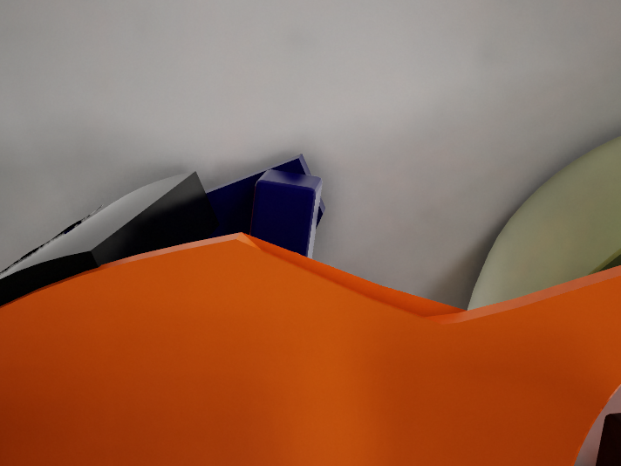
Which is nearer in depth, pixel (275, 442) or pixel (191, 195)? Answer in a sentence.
When pixel (275, 442) and pixel (191, 195) are compared by distance to the camera, the closer is pixel (275, 442).

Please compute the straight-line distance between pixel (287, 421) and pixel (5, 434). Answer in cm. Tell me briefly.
The distance separating pixel (287, 421) and pixel (5, 434) is roughly 4.1cm.

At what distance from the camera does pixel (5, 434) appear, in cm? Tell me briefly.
The estimated depth of pixel (5, 434) from the camera is 10.7cm.

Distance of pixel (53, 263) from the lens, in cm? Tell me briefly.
The scene depth at pixel (53, 263) is 10.1cm.

